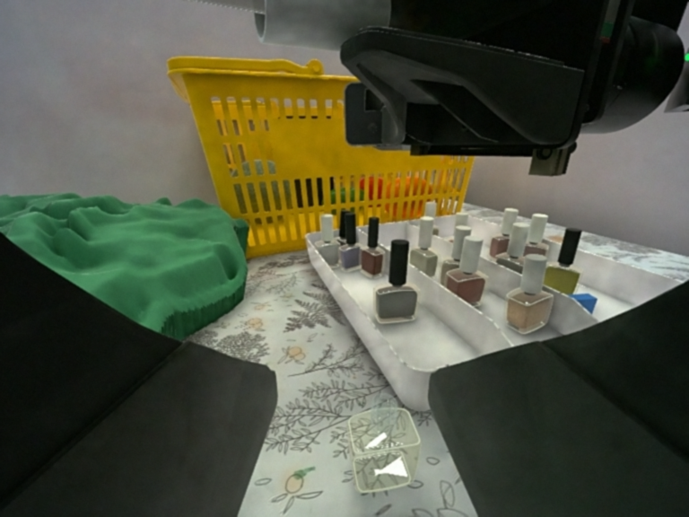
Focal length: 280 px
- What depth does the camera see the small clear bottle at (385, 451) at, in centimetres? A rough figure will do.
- 12 centimetres.
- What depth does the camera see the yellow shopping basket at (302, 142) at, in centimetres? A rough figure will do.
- 36 centimetres.
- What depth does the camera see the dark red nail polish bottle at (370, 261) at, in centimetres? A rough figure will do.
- 32 centimetres.
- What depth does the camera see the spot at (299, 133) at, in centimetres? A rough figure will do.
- 36 centimetres.
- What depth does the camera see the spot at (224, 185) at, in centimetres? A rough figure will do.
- 35 centimetres.
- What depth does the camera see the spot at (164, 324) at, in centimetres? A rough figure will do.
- 21 centimetres.
